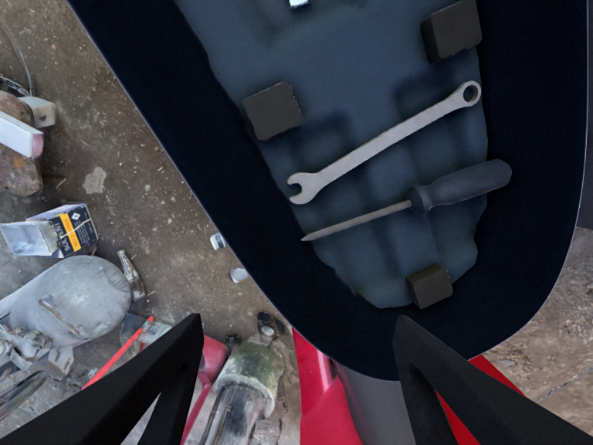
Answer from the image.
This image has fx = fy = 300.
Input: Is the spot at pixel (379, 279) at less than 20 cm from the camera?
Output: No
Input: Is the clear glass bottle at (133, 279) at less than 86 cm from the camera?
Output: No
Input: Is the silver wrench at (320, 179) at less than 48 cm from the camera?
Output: Yes
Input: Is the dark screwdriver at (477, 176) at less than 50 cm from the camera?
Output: Yes
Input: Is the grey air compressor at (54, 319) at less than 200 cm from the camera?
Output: Yes
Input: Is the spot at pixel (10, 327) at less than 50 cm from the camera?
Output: No
